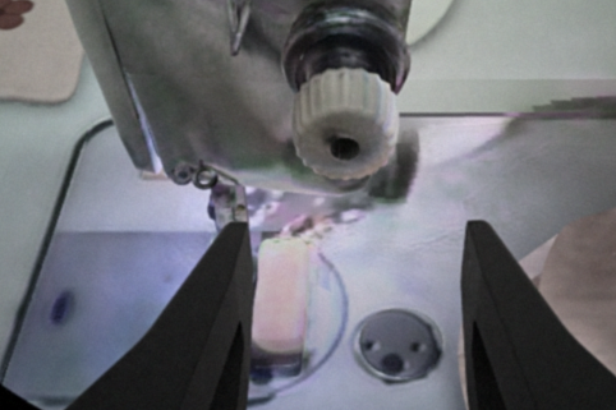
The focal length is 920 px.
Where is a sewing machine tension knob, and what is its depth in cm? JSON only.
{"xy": [335, 128], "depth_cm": 15.3}
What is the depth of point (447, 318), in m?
0.277
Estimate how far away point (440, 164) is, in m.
0.328
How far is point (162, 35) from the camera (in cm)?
18.3
